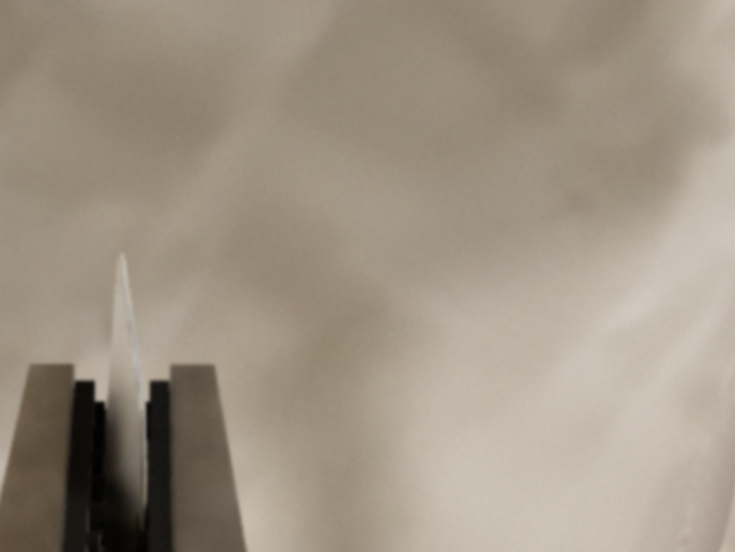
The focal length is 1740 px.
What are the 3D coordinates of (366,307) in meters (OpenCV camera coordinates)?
(0.000, 0.004, 0.251)

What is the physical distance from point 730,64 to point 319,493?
9.0 centimetres

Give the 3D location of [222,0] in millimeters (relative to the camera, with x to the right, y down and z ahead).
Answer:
(-20, -37, 235)

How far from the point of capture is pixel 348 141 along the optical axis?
0.807 feet

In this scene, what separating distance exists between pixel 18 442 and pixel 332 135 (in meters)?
0.10

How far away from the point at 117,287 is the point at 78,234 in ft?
0.22

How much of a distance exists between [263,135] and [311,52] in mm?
13

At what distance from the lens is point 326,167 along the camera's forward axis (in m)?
0.24

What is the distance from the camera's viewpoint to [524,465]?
26.7cm

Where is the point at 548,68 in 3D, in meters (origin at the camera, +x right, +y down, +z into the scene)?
(0.026, -0.030, 0.258)

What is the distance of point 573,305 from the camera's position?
26.6 centimetres

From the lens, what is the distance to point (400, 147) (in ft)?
0.82

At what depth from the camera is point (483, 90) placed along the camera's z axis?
0.834 ft

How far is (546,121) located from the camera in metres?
0.26

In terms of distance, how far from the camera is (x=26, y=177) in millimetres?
226

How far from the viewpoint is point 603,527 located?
0.902 ft

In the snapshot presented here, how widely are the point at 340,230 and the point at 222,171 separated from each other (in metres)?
0.02

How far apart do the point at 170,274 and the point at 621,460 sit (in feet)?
0.26
